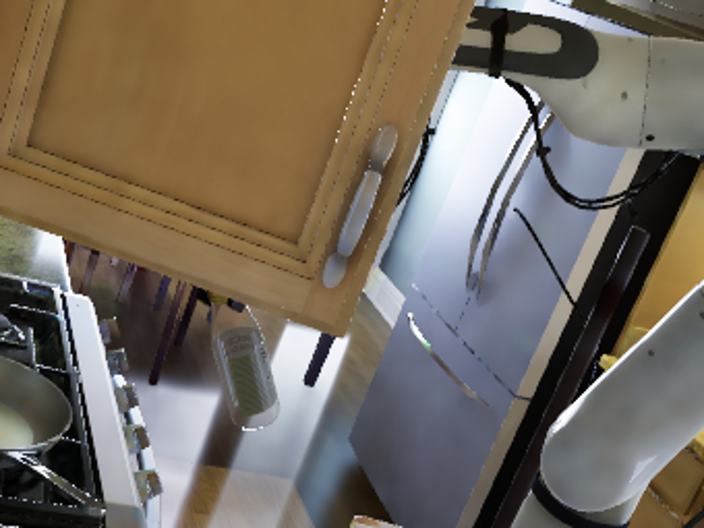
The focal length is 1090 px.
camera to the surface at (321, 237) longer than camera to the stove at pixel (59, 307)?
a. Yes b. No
b

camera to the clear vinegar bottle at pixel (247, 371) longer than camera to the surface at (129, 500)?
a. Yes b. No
b

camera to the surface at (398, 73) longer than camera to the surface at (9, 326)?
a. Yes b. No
b

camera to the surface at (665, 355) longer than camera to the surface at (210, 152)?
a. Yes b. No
a

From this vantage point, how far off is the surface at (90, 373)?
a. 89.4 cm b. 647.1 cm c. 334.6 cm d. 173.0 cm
d

